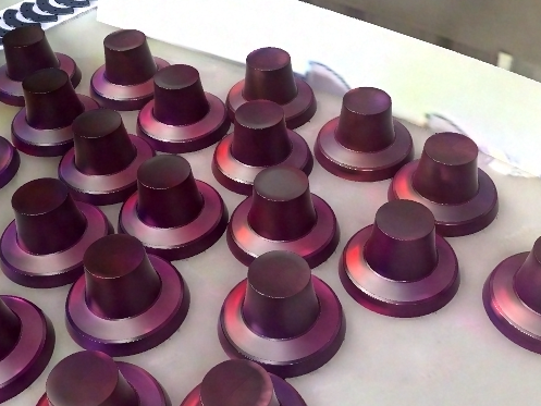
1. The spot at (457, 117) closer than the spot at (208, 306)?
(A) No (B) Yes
A
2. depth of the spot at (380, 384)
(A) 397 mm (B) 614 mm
A
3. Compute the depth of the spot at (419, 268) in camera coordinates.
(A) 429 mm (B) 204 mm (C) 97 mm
A
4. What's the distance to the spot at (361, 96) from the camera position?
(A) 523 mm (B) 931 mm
A
